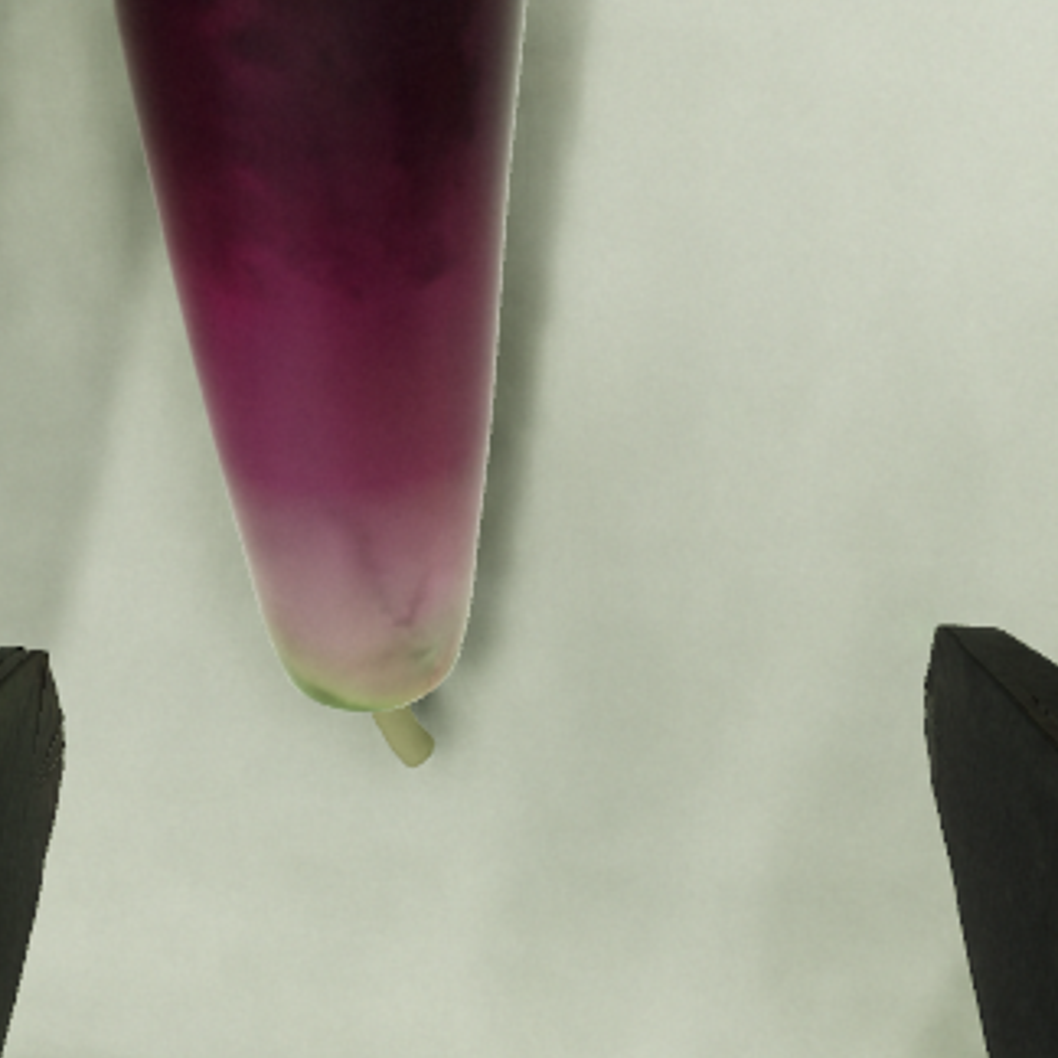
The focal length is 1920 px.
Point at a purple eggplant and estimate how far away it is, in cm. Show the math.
Location: (367, 155)
Opposite edges: (137, 133), (511, 133)
Size in pixels = 511 - 137 = 374 px
Physical size ≈ 4.1 cm
Distance = focal length · physical size / size in pixels = 1920 · 4.1 / 374 = 21.0 cm
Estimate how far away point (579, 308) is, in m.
0.251
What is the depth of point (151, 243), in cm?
24.9
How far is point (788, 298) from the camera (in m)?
0.250
